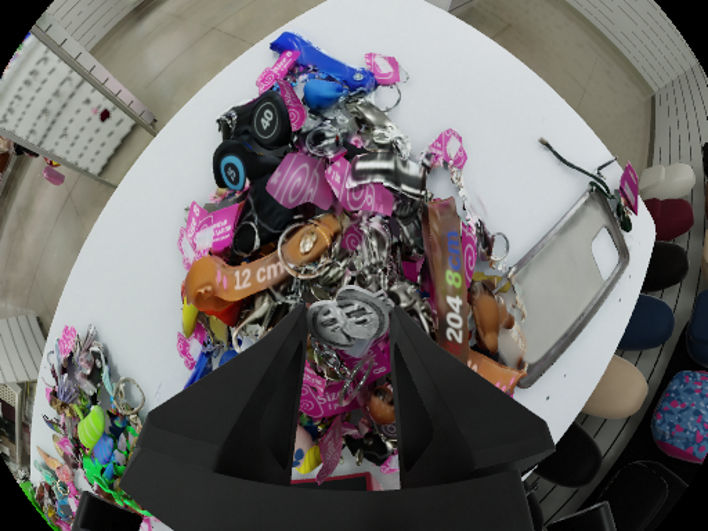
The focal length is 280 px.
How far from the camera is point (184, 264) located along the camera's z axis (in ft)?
0.564

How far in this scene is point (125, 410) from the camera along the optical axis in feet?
0.500

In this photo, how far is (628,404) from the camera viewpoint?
59.5 centimetres

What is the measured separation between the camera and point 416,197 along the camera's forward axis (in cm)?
14.1

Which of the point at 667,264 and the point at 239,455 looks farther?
the point at 667,264

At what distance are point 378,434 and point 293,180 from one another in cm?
17.5

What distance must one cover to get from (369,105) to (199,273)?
0.161 m

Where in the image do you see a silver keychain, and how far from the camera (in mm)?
(342, 320), 110 mm

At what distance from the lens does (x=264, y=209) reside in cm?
14.3

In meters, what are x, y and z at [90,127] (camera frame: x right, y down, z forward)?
(-0.880, -0.459, 0.535)

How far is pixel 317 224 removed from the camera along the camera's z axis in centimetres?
14.2

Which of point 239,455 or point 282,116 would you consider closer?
point 239,455

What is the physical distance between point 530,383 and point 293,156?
0.743 feet

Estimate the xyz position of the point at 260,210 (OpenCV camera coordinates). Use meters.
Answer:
(-0.051, -0.030, 0.143)

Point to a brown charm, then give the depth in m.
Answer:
[494, 317], 0.132 m

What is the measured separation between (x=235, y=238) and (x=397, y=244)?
0.307 feet

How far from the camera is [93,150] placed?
0.601 m

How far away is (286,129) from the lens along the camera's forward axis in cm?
16.3

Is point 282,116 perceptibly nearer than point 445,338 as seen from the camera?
No
